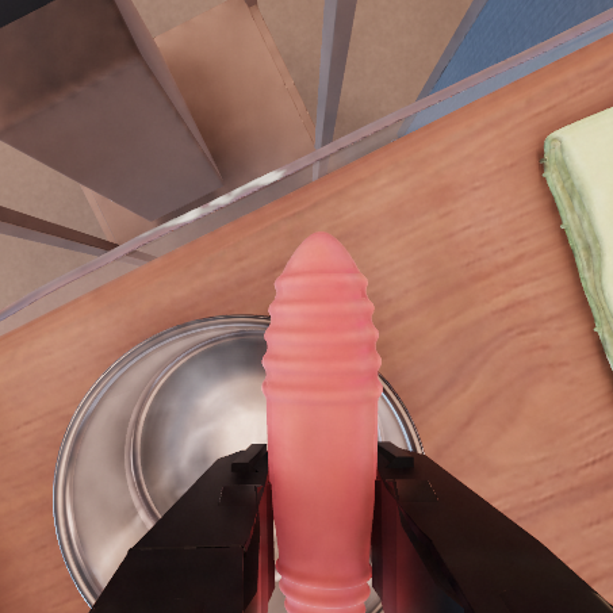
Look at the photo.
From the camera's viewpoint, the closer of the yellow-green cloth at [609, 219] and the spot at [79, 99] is the yellow-green cloth at [609, 219].
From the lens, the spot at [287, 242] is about 4.5 inches away.
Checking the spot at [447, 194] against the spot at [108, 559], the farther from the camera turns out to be the spot at [447, 194].
